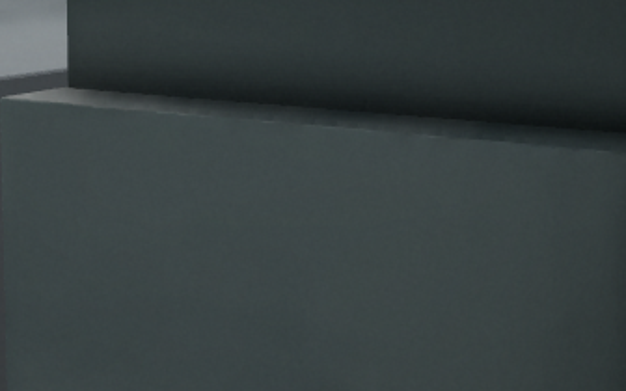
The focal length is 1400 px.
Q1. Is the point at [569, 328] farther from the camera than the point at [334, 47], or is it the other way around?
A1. point at [334, 47]

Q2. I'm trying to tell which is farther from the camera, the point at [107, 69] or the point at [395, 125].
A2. point at [107, 69]

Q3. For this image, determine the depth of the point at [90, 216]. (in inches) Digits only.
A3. 7

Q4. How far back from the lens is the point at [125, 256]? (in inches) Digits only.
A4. 7

